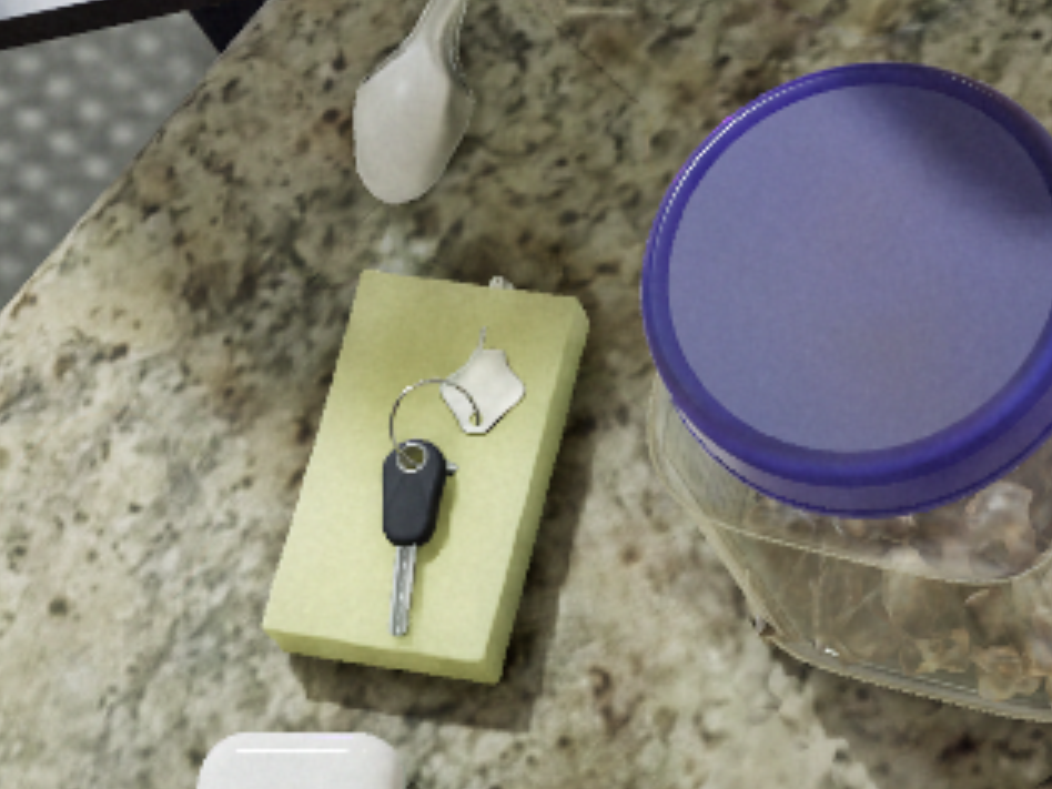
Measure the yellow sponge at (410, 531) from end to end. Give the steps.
Physical span ≈ 11.5 cm
Edges: (377, 665), (473, 286)
Apparent span = √((473 - 377)² + (665 - 286)²) = 391 px
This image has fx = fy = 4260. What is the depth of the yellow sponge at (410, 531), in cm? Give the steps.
Depth = focal length · physical span / apparent span = 4260 · 11.5 / 391 = 125.3 cm
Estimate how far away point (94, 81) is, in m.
2.486
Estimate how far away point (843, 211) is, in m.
1.049
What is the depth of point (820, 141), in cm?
105.8
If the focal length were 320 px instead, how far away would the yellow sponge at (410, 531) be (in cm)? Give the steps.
Depth = focal length · physical span / apparent span = 320 · 11.5 / 391 = 9.4 cm
